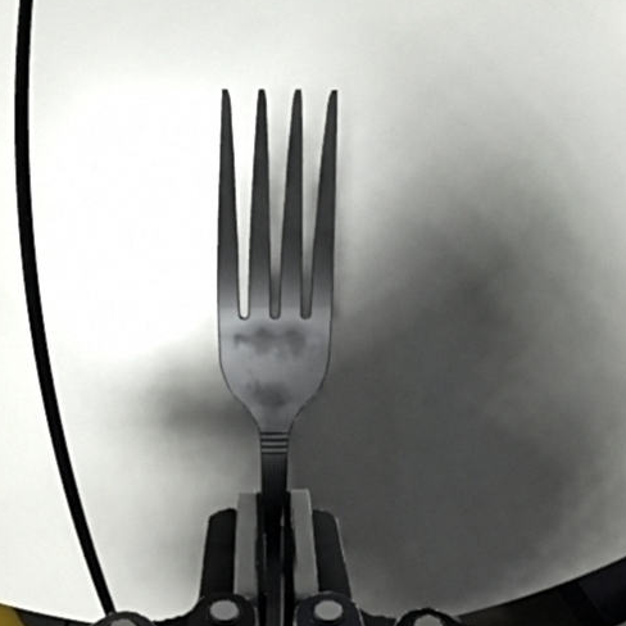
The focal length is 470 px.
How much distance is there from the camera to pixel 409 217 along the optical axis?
14.4 centimetres

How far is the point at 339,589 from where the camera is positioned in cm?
9.0

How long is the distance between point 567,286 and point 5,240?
0.656ft

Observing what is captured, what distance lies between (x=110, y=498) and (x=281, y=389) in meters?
0.108

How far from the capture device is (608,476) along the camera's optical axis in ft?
0.643

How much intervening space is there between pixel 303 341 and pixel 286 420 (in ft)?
0.061

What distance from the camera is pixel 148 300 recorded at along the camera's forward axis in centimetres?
14.2

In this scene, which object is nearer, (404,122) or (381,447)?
(404,122)

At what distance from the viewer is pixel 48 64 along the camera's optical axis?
0.115 metres

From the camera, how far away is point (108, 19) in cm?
11.3

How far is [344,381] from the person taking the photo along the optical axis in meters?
0.158

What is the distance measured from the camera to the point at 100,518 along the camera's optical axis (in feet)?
0.546

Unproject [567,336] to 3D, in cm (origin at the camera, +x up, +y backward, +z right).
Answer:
(-1.3, -16.6, 10.0)

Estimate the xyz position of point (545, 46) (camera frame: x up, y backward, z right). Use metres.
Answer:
(0.089, -0.132, 0.086)

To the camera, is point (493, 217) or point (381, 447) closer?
point (493, 217)

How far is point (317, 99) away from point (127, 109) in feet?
0.192

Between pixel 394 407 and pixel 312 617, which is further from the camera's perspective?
pixel 394 407
